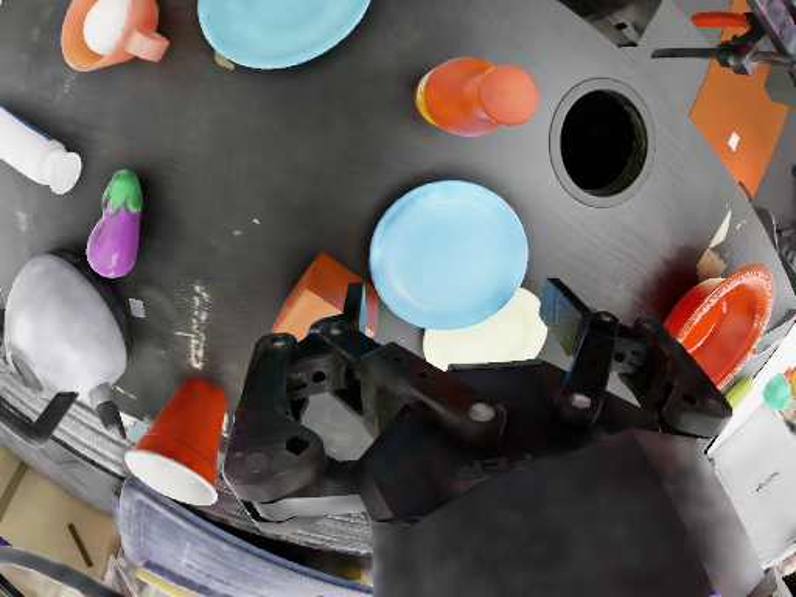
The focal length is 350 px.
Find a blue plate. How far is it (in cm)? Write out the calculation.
Position in the image: (476, 241)
Opposite edges: (368, 255), (527, 255)
Size in pixels = 527 - 368 = 159 px
Real size ≈ 9.8 cm
Depth = focal length · real size / size in pixels = 350 · 9.8 / 159 = 21.6 cm
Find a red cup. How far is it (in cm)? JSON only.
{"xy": [195, 428], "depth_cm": 22.5}
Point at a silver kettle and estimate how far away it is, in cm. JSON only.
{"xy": [56, 317], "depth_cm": 16.5}
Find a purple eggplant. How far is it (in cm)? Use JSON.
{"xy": [117, 221], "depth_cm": 16.4}
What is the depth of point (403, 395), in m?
0.083
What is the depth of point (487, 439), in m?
0.069
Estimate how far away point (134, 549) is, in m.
0.283
